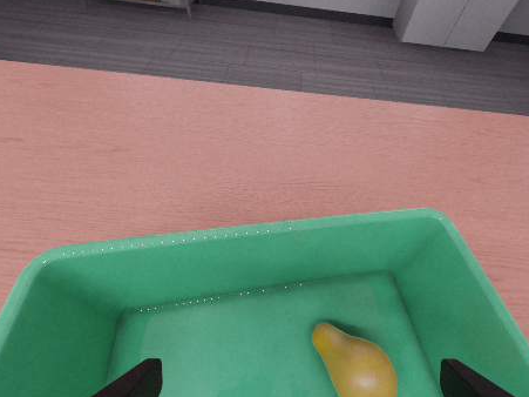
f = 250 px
Operator: how far to strafe and how far to raise or lower to aim at the yellow pear
Report lengths in centimeters. Format: JSON Count right and down as positive.
Robot: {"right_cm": 5.5, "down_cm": 13.7}
Operator: Determine how far the end effector tips are from the surface at 307,147. Report lengths in centimeters. Format: JSON
Robot: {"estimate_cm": 44.9}
Operator: The surface at 15,327 is on the left or the right of the end effector? Format: JSON
Robot: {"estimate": "left"}
Operator: Lateral offset direction of the surface at 429,340 relative to the TCP: left or right? Format: JSON
Robot: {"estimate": "right"}
Operator: Would moving the gripper 10 centimeters in its pointing direction leave it still before the yellow pear? Format: JSON
Robot: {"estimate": true}
Operator: Question for the scene: gripper goes 22 centimeters ahead in its facing direction — is the surface at 15,327 still beyond it? Format: JSON
Robot: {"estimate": false}
